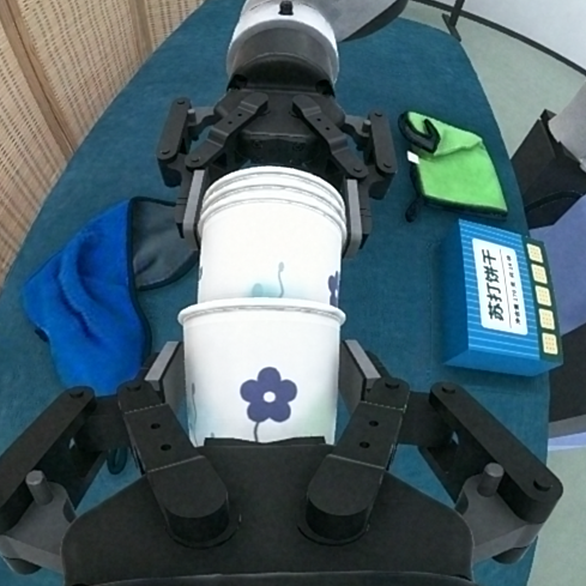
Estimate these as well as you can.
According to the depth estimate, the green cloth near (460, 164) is 19.1 inches from the camera.
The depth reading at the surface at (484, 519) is 2.5 inches.
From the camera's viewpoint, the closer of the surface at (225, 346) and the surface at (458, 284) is the surface at (225, 346).
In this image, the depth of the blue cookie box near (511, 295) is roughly 13.6 inches.
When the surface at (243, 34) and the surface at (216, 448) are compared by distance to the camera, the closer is the surface at (216, 448).
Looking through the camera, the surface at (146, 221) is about 15.9 inches away.
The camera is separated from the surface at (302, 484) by 2.7 inches.
